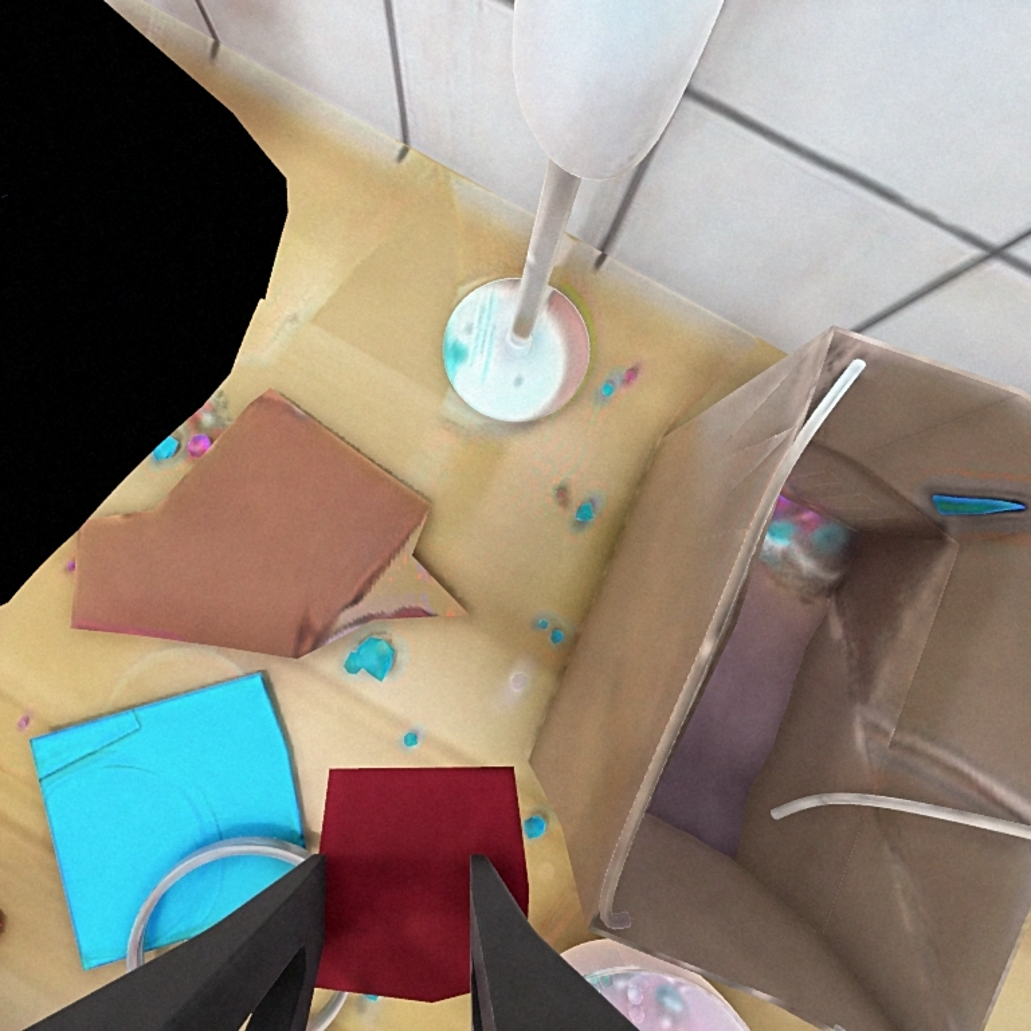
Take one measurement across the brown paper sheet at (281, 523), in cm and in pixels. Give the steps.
True size ~ 14.0 cm
Endpoints: (73, 577), (411, 490)
Size in pixels = sqrt((411 - 73)**2 + (577 - 490)**2) = 349 px
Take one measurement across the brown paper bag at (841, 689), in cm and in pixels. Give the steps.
True size ~ 15.5 cm
Endpoints: (721, 982), (973, 373)
Size in pixels = sqrt((973 - 721)**2 + (982 - 373)**2) = 659 px
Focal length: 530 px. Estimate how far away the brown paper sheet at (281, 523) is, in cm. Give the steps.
Distance from the camera = focal length * true size / size in pixels = 530 * 14.0 / 349 = 21.3 cm
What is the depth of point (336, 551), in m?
0.22
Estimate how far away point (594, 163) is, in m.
0.10
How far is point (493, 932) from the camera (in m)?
0.07
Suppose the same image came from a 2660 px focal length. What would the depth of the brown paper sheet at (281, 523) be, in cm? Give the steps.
Distance from the camera = focal length * true size / size in pixels = 2660 * 14.0 / 349 = 106.7 cm
